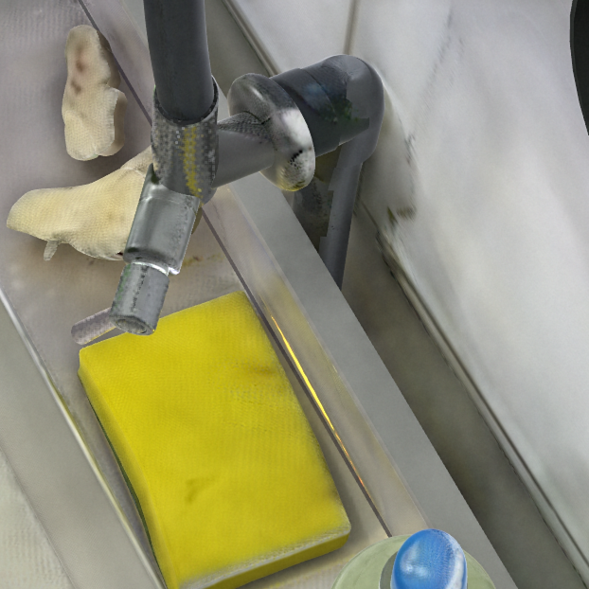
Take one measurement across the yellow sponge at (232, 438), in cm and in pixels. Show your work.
True size ≈ 8.1 cm
Edges: (126, 483), (302, 409)
Size in pixels = √((302 − 126)² + (483 − 409)²) = 191 px
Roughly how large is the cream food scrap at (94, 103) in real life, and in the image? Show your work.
True size ≈ 5.7 cm
Edges: (92, 159), (98, 30)
Size in pixels = √((98 − 92)² + (159 − 30)²) = 129 px
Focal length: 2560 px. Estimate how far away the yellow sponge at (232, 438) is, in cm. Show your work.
Depth = focal length × true size / size in pixels = 2560 × 8.1 / 191 = 108.6 cm
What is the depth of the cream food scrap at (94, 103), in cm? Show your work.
Depth = focal length × true size / size in pixels = 2560 × 5.7 / 129 = 113.1 cm
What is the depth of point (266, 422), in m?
1.059
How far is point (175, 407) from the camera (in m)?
1.061
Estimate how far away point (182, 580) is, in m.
1.033
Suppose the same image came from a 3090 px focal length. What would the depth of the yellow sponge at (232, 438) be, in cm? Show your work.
Depth = focal length × true size / size in pixels = 3090 × 8.1 / 191 = 131.0 cm
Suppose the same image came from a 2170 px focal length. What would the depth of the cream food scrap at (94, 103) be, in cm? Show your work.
Depth = focal length × true size / size in pixels = 2170 × 5.7 / 129 = 95.9 cm
